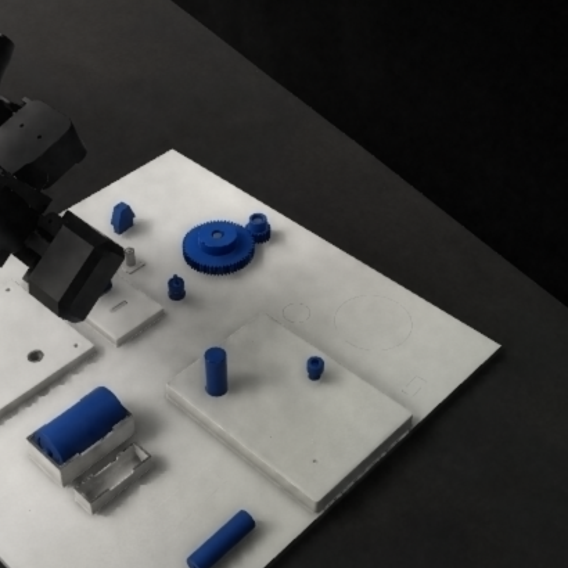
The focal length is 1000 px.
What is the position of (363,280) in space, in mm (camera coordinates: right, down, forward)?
(67, -3, 847)

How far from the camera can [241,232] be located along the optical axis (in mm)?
876

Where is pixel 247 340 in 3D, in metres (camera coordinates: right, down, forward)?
(-0.028, 0.043, 0.776)

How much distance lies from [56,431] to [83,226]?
0.465ft

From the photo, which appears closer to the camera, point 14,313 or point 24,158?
point 24,158

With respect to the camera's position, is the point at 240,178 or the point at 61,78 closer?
the point at 240,178

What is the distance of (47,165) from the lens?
26.70 inches

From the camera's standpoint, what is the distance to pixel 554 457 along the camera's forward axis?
726 millimetres

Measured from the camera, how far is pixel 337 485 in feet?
2.236

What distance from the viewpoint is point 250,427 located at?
71.4 cm

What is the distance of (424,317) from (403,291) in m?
0.034

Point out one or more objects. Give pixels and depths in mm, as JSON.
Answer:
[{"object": "large blue cylinder", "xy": [99, 407], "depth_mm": 701}, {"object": "thin blue cylinder", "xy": [204, 561], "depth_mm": 637}]

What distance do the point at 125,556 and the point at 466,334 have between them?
0.320 m

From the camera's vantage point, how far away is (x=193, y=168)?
3.147 feet

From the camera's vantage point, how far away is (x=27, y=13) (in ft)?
3.924

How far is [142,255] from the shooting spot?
0.866m

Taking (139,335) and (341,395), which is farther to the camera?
(139,335)

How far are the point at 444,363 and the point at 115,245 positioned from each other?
27.4 centimetres
